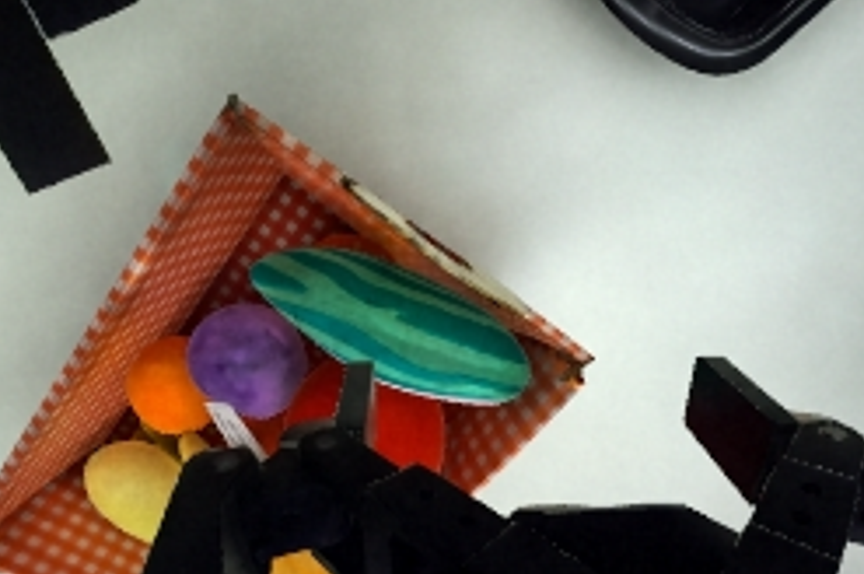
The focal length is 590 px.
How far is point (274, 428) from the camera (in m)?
0.317
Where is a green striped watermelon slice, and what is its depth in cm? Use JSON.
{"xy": [407, 309], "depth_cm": 23.8}
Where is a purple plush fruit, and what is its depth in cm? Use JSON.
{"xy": [225, 355], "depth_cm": 27.6}
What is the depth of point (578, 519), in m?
0.099
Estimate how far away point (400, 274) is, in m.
0.250
